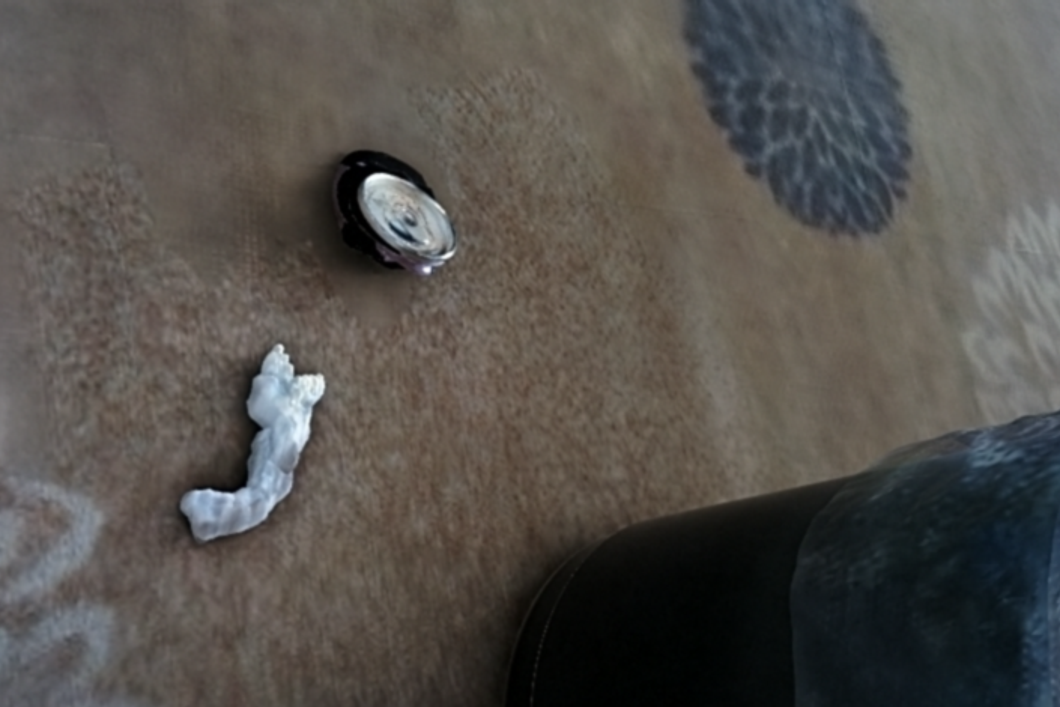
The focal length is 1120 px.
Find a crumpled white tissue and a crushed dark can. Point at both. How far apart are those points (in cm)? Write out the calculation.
Crumpled white tissue: pixel (290, 420), depth ≈ 50.1 cm
Crushed dark can: pixel (400, 211), depth ≈ 54.2 cm
Gap across the image ≈ 11.3 cm
Depth gap = 54.2 − 50.1 = 4.1 cm
Total distance = √(gap across the image² + depth gap²) = √(11.3² + 4.1²) = 12.0 cm
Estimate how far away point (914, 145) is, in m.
0.907
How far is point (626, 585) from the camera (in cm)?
51.1
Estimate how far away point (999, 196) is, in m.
0.966
